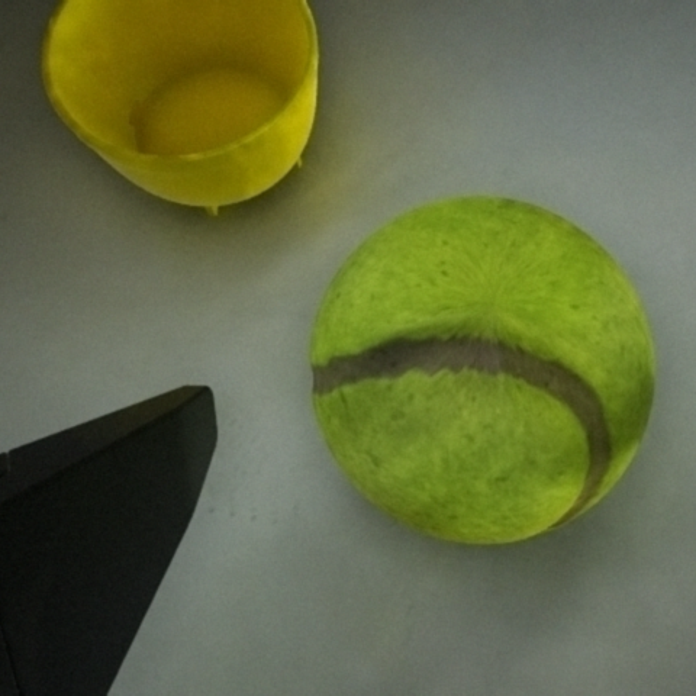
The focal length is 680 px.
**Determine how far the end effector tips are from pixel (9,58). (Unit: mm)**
176 mm

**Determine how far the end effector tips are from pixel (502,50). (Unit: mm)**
125 mm

